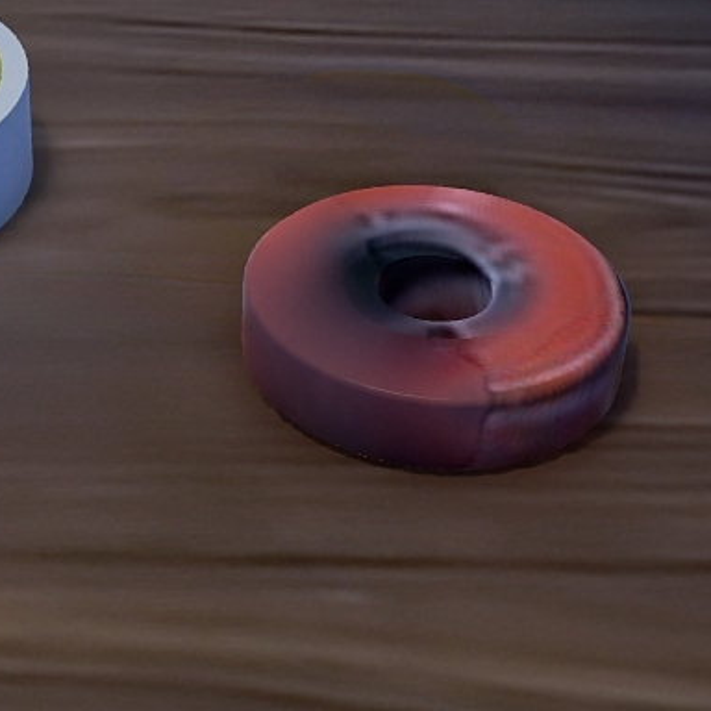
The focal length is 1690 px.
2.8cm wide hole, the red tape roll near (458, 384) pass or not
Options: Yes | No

No

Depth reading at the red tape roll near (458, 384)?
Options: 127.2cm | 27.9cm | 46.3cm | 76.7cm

27.9cm

